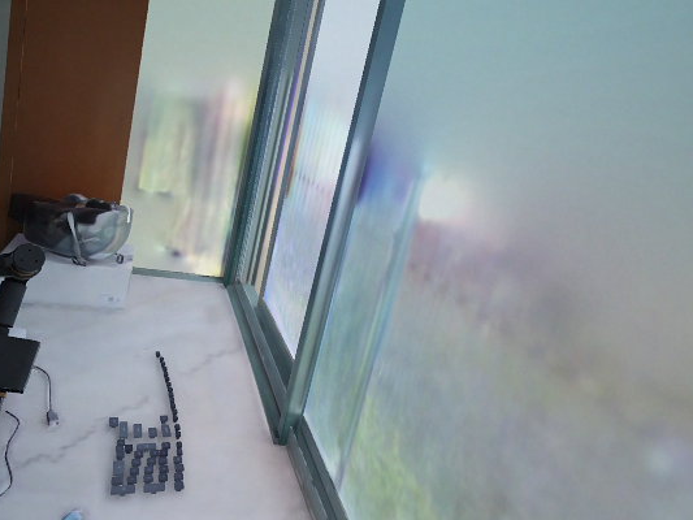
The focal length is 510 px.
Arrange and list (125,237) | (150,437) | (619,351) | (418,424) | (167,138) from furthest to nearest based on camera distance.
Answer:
(167,138)
(125,237)
(150,437)
(418,424)
(619,351)

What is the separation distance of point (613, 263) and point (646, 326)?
60 millimetres

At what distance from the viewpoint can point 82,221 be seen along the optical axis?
1375mm

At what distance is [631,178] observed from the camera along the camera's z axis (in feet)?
1.383

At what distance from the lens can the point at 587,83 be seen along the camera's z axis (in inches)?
18.81

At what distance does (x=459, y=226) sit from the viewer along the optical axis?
63.6cm

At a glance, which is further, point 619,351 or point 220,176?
point 220,176

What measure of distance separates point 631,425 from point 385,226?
493mm

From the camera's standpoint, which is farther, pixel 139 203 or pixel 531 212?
pixel 139 203

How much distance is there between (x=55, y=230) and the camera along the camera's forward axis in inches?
54.88

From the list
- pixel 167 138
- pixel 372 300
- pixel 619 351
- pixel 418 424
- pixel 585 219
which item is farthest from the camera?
pixel 167 138

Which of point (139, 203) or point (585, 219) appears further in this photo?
point (139, 203)

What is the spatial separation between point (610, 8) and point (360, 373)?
1.961 ft

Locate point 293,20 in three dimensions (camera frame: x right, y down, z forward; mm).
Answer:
(-177, -793, 1692)

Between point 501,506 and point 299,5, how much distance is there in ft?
5.336

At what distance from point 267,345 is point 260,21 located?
106.3cm

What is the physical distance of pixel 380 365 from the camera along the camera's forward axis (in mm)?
781

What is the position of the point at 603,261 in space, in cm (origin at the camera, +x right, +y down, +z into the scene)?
(21.7, 0.2, 43.5)

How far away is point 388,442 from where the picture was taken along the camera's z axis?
28.70 inches

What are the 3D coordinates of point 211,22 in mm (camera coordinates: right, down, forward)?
(-436, -764, 1647)

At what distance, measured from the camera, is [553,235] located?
0.492 meters

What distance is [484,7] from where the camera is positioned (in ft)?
2.128

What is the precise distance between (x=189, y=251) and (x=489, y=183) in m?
1.462
